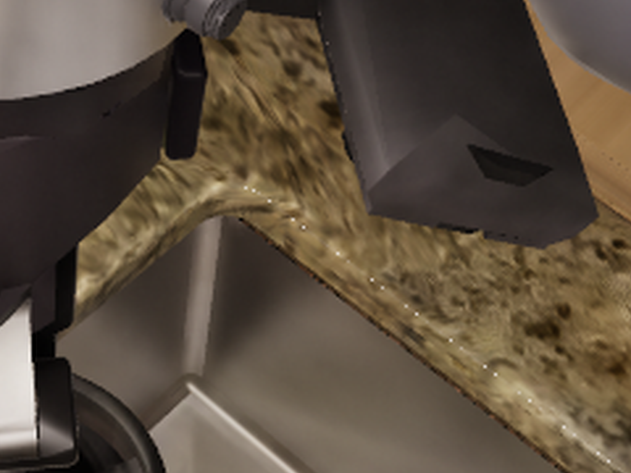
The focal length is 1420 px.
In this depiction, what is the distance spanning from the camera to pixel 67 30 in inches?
8.67

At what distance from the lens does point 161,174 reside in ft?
1.692

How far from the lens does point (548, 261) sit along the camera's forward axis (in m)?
0.516

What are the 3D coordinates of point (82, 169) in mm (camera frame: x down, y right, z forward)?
(-13, -44, 266)

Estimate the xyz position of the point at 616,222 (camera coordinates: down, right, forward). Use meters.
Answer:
(-0.005, 0.108, 0.531)

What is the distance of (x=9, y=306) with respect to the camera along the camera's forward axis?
288mm

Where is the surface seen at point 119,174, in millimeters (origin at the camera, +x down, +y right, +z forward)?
(-12, -39, 278)

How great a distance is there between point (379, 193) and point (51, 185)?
65mm

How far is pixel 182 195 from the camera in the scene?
20.14 inches

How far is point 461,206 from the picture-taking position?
24.8cm

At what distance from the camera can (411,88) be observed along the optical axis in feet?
0.795

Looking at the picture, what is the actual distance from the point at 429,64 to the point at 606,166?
47.2cm

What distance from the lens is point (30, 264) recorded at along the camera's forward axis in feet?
0.921

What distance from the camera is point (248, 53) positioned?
55.6cm
